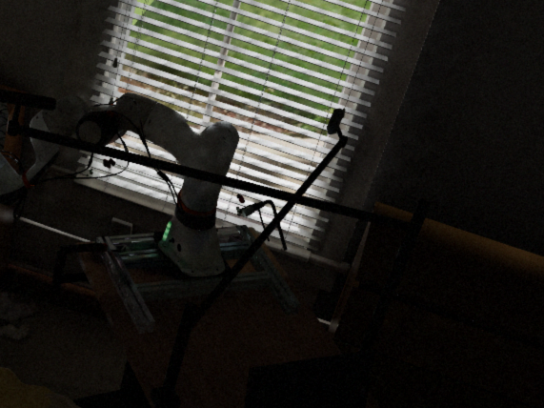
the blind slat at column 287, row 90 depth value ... 3.69 m
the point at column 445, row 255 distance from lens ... 3.76 m
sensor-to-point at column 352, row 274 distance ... 3.88 m
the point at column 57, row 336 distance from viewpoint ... 4.12 m
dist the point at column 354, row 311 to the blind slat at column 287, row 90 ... 0.76 m
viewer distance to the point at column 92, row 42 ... 3.77 m
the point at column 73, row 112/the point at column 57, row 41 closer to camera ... the point at column 73, row 112
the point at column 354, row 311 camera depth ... 3.61 m
